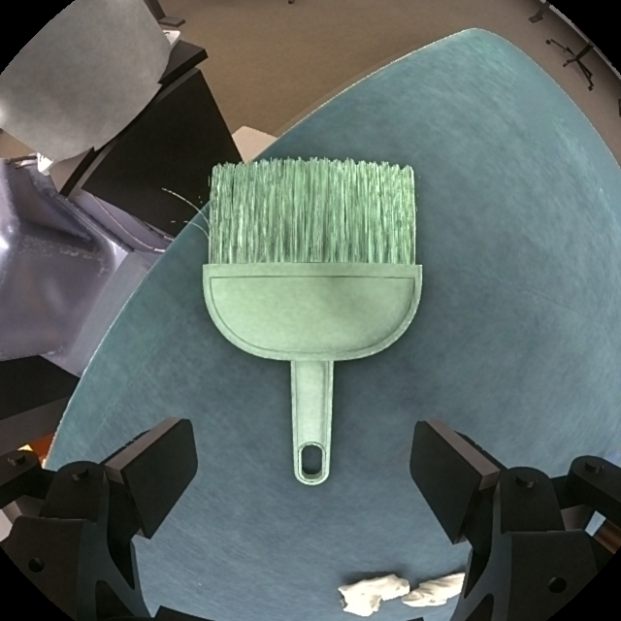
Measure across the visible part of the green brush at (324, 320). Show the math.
Real span: about 10.4 cm
Edge pixels: (213, 320), (411, 320)
Apparent span = 411 - 213 = 198 px
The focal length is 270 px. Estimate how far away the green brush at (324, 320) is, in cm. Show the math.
Distance = focal length * real span / apparent span = 270 * 10.4 / 198 = 14.2 cm
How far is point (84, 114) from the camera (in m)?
0.107
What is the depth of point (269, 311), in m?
0.136
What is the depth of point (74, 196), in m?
0.241
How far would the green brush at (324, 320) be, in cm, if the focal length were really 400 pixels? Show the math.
Distance = focal length * real span / apparent span = 400 * 10.4 / 198 = 21.0 cm
